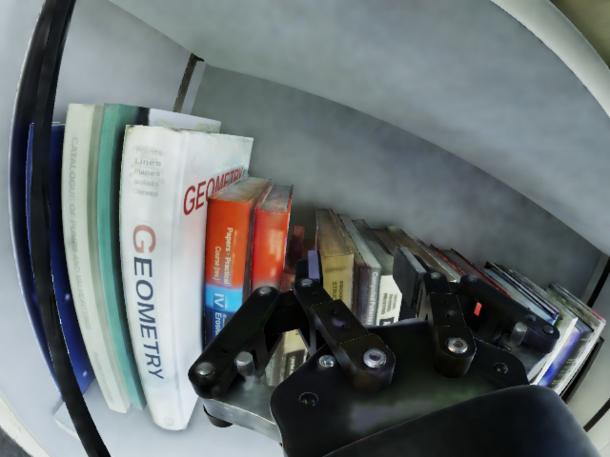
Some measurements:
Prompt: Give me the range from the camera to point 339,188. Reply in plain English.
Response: In camera coordinates, point 339,188 has a depth of 37.3 centimetres.

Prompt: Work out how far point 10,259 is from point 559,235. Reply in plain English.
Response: The vector from point 10,259 to point 559,235 has a length of 77.9 centimetres.

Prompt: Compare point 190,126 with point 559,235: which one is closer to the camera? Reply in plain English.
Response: Between point 559,235 and point 190,126, the nearer to the camera turns out to be point 190,126.

